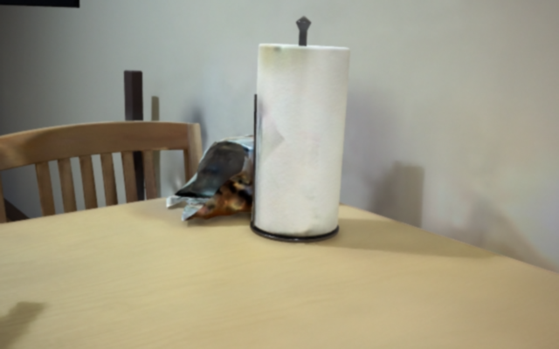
Q: How much farther than the white paper towel roll near (286, 184) is the snack bag near (212, 184) from the camera?
A: 285 mm.
Q: How much farther than the spot at pixel (112, 311) is the spot at pixel (368, 99) from the camera?
A: 517 mm.
Q: How much farther than the spot at pixel (360, 314) is the spot at pixel (487, 268) from the camera?
A: 152 mm.
Q: How much farther than the spot at pixel (342, 322) is the spot at pixel (55, 57) from the camera?
A: 1843 mm.
Q: How far off is the spot at pixel (115, 37) from whoever took this picture?
A: 2030 mm.
